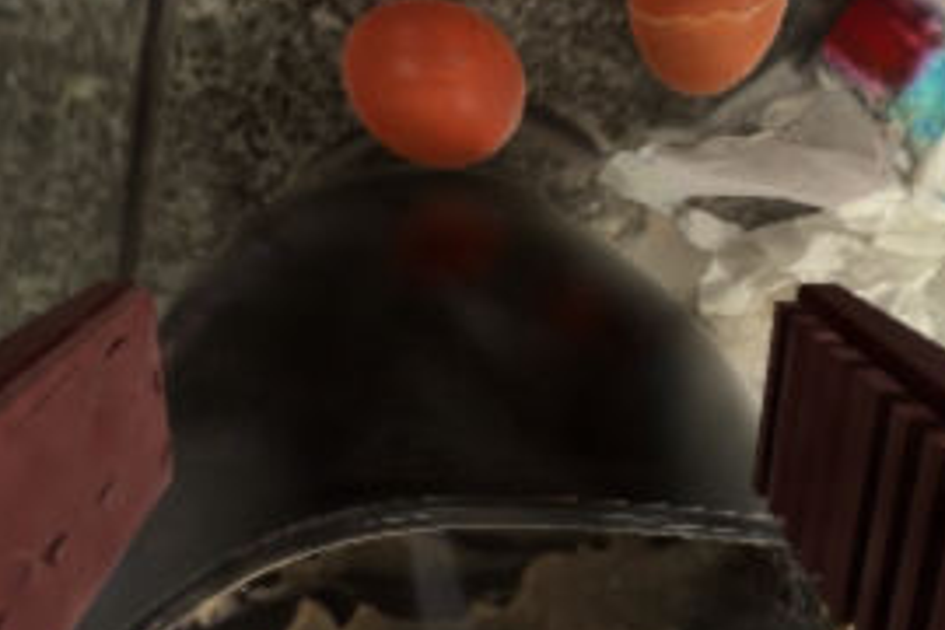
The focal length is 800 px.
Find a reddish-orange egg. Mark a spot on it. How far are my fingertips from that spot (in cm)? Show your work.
Where the fingertips would meet: pixel (463, 389), depth ≈ 8.1 cm
Reddish-orange egg: pixel (393, 61), depth ≈ 20.8 cm
Forward = object depth − fingertip depth = 20.8 − 8.1 = 12.7 cm
Right of the fingertips ≈ -1.4 cm
Down from the fingertips ≈ -6.7 cm
Distance = √(forward² + right² + down²) = √(12.7² + (-1.4)² + (-6.7)²) = 14.4 cm
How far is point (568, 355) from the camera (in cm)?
16.7
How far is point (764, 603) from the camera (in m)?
0.262
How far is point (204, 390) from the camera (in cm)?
17.9
